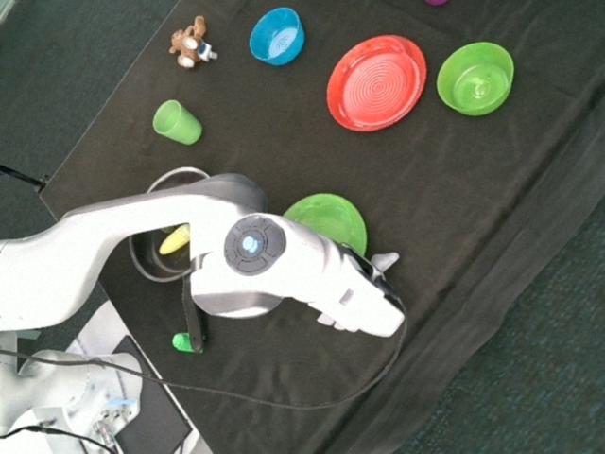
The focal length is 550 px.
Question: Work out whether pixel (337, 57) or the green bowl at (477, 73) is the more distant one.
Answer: I think pixel (337, 57).

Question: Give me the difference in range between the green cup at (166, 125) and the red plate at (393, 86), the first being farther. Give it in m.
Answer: The green cup at (166, 125) is 0.204 meters farther back.

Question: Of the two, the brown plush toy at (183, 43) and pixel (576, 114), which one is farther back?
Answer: The farther one is the brown plush toy at (183, 43).

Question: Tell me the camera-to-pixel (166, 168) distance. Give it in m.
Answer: Around 1.219 meters.

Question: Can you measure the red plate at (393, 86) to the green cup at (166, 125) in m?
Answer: ~0.497 meters

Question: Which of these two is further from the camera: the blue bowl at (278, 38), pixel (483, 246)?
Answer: I'd go with the blue bowl at (278, 38).

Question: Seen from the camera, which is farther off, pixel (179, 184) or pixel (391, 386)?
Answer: Pixel (179, 184) is deeper.

